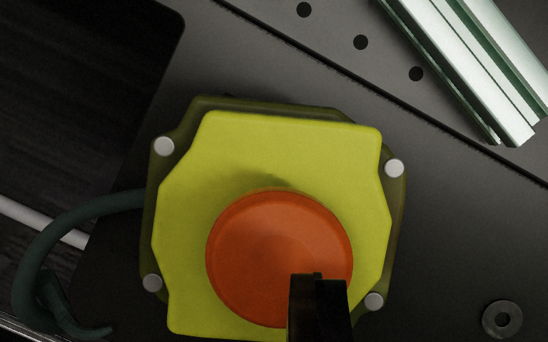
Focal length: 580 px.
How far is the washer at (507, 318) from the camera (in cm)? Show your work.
Real size ≈ 2.0 cm
Endpoints: (480, 318), (523, 318)
Size in the image = 523 - 480 = 43 px
Distance = focal length · real size / size in the image = 580 · 2.0 / 43 = 27.0 cm
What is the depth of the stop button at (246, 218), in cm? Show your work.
Real size ≈ 8.9 cm
Endpoints: (143, 206), (398, 236)
Size in the image = √((398 - 143)² + (236 - 206)²) = 257 px
Distance = focal length · real size / size in the image = 580 · 8.9 / 257 = 20.1 cm
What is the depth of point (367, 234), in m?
0.19
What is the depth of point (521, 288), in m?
0.26
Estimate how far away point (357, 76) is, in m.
0.23
